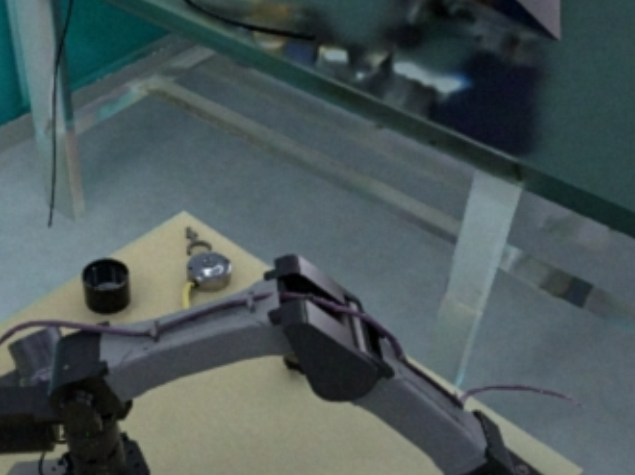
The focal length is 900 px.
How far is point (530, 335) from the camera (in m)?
2.388
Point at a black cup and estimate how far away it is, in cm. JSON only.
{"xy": [108, 277], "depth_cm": 137.5}
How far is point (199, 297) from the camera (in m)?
1.377
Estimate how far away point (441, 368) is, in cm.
197.3
